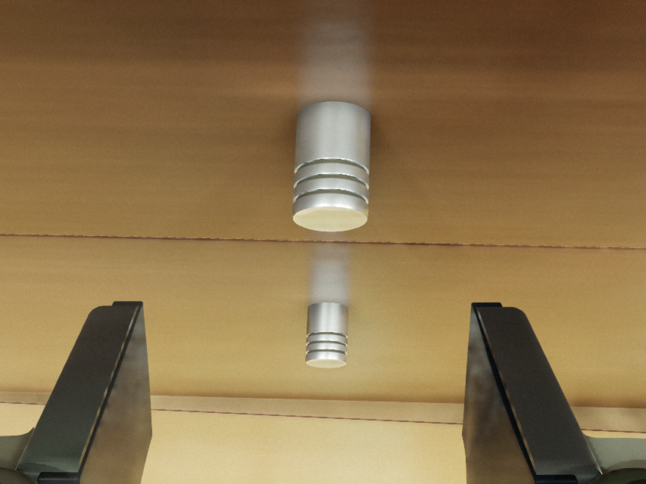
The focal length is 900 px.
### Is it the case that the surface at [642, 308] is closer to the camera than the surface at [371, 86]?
No.

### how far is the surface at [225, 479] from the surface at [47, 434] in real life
838 mm.

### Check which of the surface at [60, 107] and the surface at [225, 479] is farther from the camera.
The surface at [225, 479].

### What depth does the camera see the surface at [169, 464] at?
737 mm.

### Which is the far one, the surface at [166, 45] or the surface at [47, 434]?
The surface at [166, 45].

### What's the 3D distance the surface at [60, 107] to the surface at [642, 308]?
175 mm.

